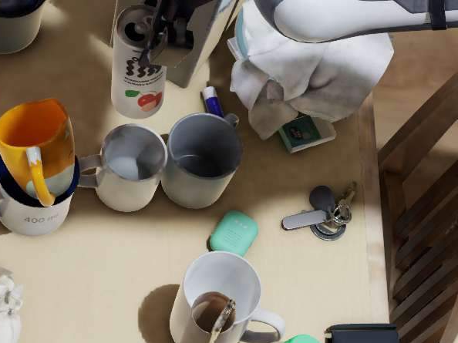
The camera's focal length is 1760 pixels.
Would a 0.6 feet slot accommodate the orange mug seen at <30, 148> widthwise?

yep

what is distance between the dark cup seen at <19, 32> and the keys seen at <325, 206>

It's about 1.4 feet.

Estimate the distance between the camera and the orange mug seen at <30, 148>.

I'd say 6.3 feet.

